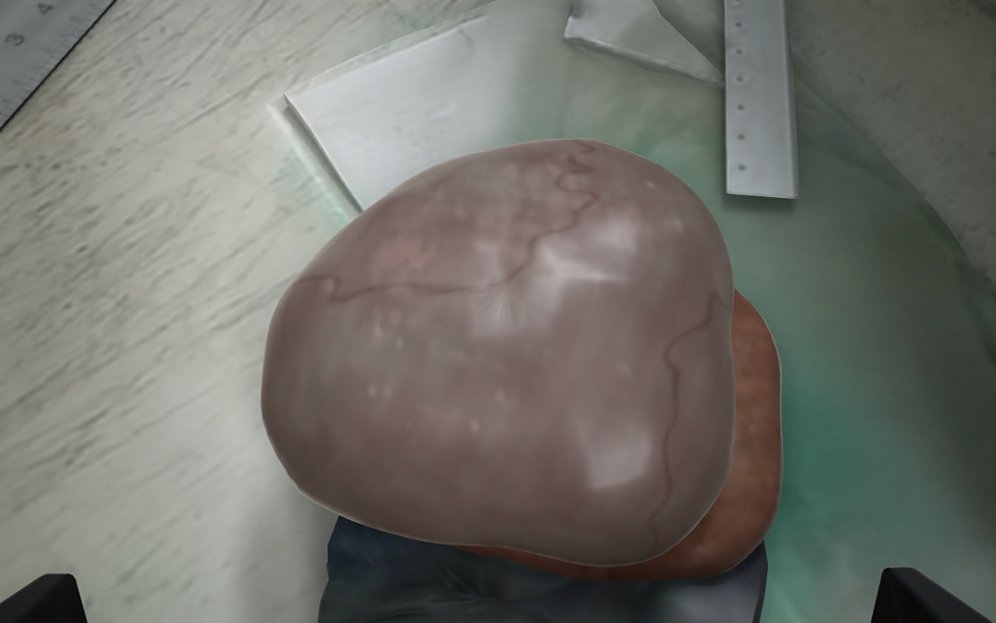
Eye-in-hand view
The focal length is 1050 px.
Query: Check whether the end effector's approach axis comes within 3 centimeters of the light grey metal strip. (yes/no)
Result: no
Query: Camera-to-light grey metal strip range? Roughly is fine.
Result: approx. 20 centimeters
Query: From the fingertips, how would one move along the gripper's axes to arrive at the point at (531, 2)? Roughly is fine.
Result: right by 1 centimeter, up by 3 centimeters, forward by 15 centimeters
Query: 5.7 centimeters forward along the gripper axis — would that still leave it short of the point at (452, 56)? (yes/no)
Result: yes
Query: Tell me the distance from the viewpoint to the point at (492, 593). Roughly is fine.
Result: approx. 15 centimeters
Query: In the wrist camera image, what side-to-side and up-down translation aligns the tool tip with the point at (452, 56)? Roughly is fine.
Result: left by 1 centimeter, up by 2 centimeters
